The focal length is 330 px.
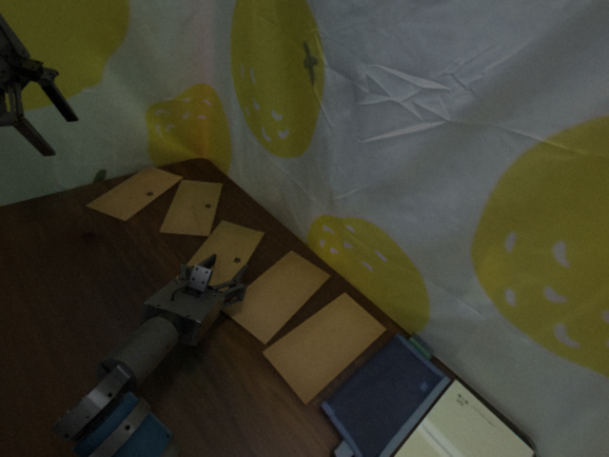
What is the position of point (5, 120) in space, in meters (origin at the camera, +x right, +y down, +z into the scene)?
(-0.462, -0.167, 0.510)

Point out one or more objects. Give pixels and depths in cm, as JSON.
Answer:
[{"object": "tan envelope", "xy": [194, 208], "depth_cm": 79.3}, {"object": "blue zipper pouch", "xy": [367, 422], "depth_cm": 48.5}]

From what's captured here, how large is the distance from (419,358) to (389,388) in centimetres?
8.6

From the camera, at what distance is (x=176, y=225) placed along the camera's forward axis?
746 mm

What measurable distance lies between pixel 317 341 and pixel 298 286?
124 millimetres

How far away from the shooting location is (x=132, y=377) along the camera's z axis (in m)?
0.340

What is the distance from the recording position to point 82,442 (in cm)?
28.2

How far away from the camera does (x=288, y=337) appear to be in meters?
0.576

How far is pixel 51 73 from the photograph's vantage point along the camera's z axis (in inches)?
23.34

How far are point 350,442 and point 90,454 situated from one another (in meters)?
0.325

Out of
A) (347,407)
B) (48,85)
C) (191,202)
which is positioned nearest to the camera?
(347,407)

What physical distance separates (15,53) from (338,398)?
73.0 centimetres

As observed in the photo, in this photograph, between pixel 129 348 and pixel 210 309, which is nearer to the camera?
pixel 129 348

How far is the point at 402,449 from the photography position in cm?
46.6

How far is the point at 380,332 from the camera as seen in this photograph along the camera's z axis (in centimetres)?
61.2

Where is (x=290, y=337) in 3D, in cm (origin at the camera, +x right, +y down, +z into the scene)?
(-2.4, 19.0, 57.7)

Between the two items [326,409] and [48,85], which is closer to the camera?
[326,409]

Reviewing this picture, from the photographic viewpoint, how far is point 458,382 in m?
0.556
